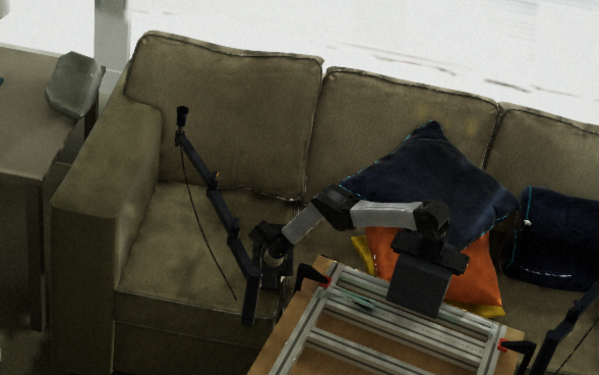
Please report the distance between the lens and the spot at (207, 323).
282 cm.
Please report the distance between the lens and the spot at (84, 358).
296 cm.
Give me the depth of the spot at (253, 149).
311 cm.
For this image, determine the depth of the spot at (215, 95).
308 cm.
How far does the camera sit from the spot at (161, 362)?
298 cm.
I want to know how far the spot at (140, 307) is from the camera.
282 cm.
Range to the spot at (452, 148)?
303 cm.
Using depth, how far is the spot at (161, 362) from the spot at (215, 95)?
88 cm.
